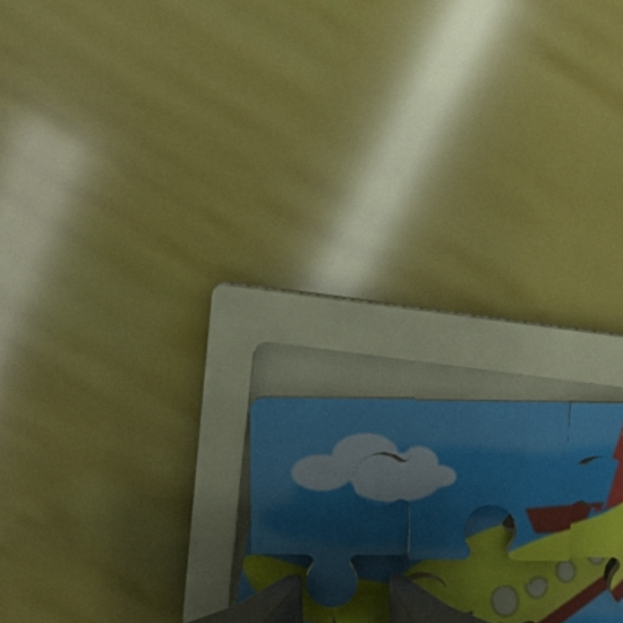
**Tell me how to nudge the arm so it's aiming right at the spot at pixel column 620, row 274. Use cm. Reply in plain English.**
Roughly 5.0 cm right and 6.3 cm up.

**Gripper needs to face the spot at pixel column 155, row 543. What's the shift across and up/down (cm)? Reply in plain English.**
Just 3.7 cm left and 1.0 cm up.

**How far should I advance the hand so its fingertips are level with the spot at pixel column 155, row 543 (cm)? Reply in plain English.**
The spot at pixel column 155, row 543 is 0.6 cm ahead.

